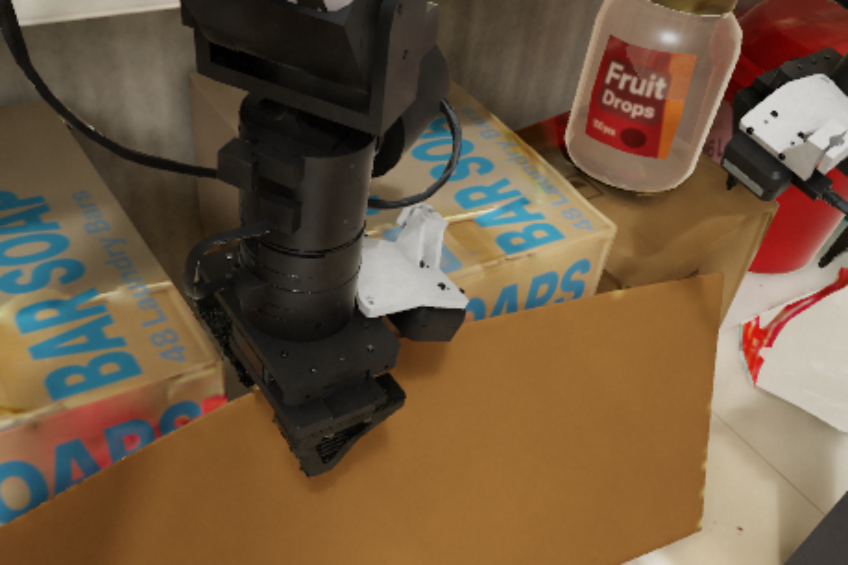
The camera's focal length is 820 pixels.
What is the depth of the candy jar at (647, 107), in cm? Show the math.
Actual size ≈ 17.0 cm
Edges: (625, 190), (674, 11)
Size in the image = sqrt((674 - 625)^2 + (190 - 11)^2) = 186 px
Distance = focal length * actual size / size in the image = 820 * 17.0 / 186 = 74.9 cm
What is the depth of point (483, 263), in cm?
57.9
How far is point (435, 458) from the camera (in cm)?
61.4
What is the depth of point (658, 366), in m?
0.695
